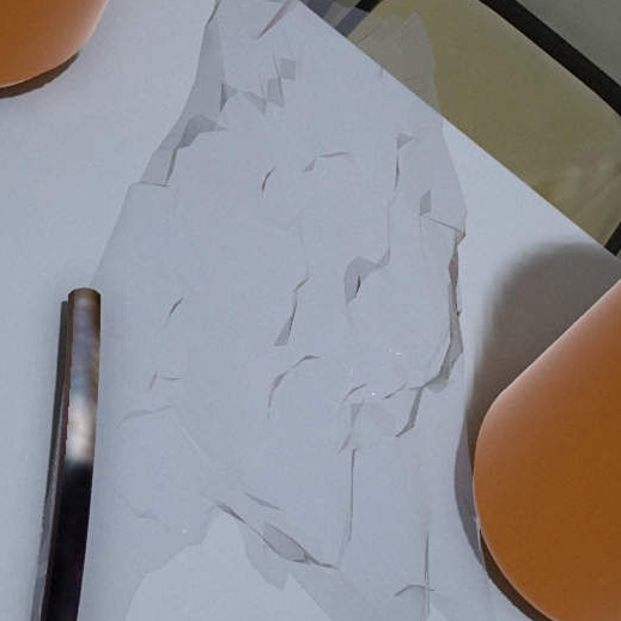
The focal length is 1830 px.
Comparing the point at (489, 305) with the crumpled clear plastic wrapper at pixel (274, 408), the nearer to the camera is the crumpled clear plastic wrapper at pixel (274, 408).
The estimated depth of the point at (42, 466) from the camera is 12.1 inches.
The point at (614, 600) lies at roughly 12.3 inches from the camera.
